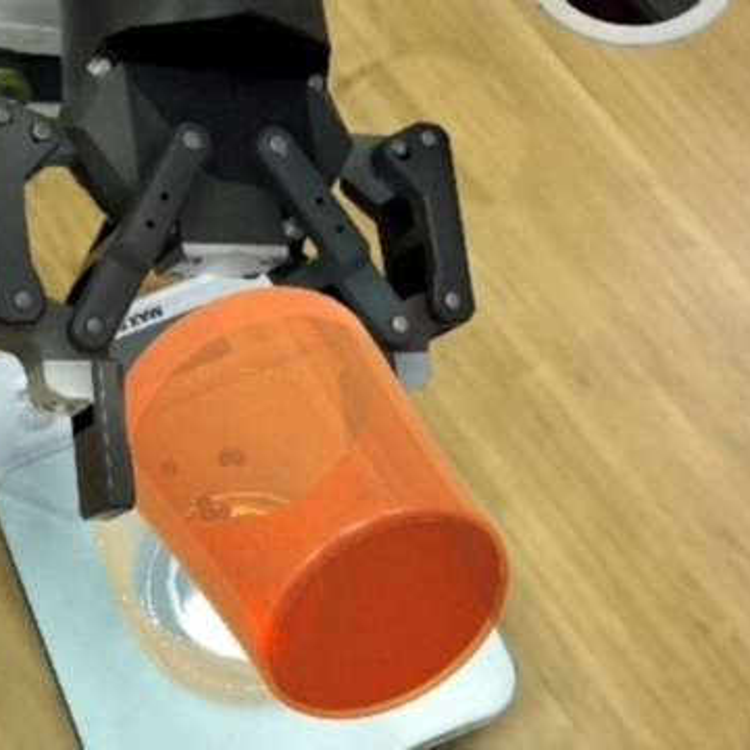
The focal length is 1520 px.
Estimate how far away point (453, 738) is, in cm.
53.9
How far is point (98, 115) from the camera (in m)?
0.391
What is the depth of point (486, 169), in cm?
62.4
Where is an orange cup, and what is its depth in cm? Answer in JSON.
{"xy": [232, 436], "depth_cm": 34.3}
